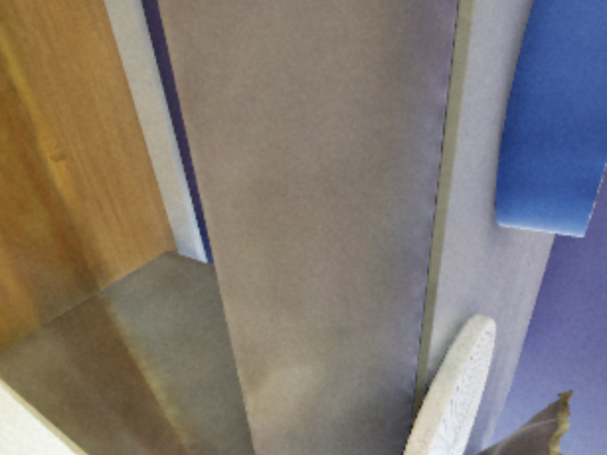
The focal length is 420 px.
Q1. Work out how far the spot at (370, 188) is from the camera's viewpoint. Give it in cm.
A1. 10.9 centimeters

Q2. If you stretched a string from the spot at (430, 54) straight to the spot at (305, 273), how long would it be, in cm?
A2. 6.9 centimeters

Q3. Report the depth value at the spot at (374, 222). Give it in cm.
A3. 11.2 centimeters

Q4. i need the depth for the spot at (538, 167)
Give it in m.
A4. 0.126 meters

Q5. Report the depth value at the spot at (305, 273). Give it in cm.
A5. 13.4 centimeters

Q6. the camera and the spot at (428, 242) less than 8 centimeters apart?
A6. No

